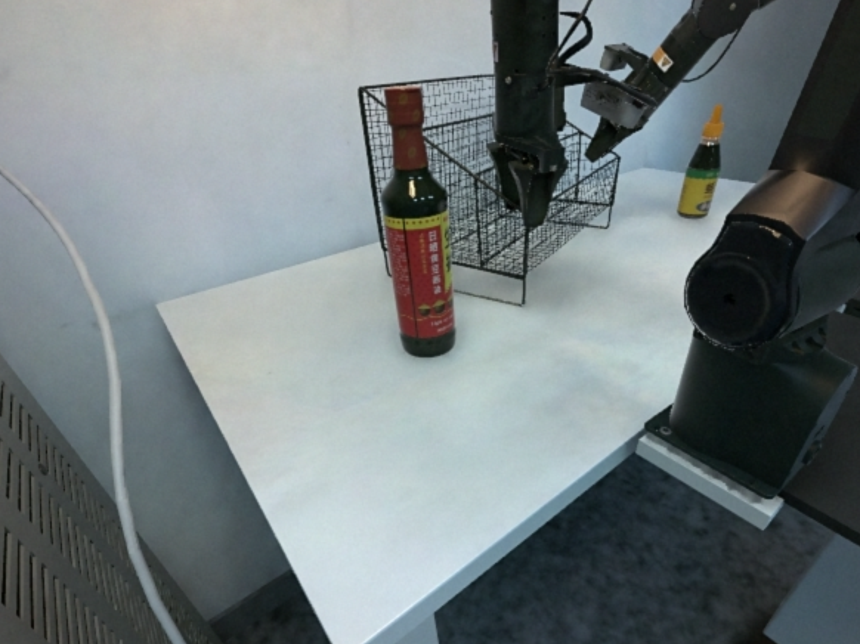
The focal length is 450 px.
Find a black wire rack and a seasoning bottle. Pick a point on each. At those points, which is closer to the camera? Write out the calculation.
Black wire rack: pixel (503, 302), depth ≈ 58.4 cm
Seasoning bottle: pixel (410, 200), depth ≈ 38.6 cm
Compare the depths: 38.6 < 58.4
Answer: seasoning bottle
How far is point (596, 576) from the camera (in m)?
1.06
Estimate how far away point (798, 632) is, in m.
0.66
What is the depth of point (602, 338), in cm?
50.3
